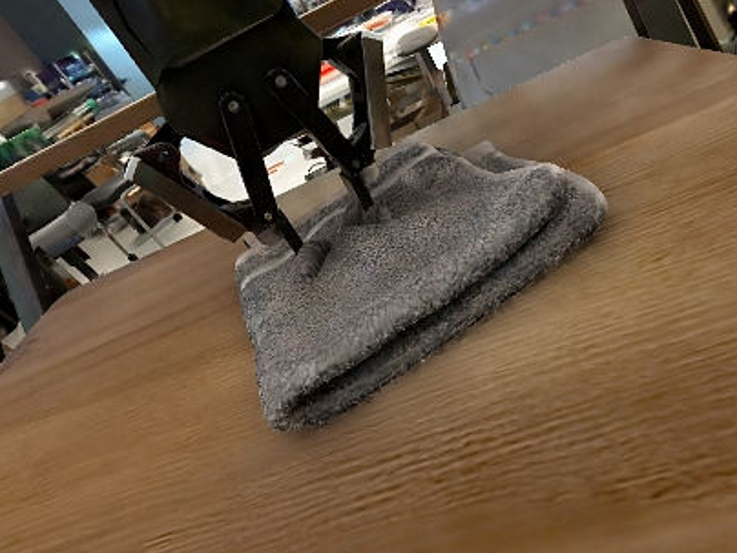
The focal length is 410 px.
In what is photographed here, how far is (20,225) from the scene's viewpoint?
0.464m

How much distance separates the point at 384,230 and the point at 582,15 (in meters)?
0.969

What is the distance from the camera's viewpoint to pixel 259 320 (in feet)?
0.774

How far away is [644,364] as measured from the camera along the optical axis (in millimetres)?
138

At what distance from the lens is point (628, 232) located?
181mm

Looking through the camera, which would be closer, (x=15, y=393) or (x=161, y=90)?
(x=161, y=90)

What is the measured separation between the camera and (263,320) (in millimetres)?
233

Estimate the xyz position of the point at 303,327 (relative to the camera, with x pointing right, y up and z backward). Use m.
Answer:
(-0.029, -0.022, -0.195)

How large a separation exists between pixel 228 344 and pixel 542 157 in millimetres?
229

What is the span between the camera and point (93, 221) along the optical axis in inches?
72.16

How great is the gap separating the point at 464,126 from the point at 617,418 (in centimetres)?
27.8

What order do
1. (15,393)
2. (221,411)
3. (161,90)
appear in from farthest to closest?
(15,393), (221,411), (161,90)

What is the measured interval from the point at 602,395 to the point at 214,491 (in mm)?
156

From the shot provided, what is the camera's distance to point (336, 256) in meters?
0.243

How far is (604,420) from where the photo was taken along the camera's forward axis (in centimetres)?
13.2

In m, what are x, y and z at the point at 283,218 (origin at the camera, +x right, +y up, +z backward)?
(-0.046, 0.034, -0.230)

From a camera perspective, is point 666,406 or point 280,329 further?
point 280,329
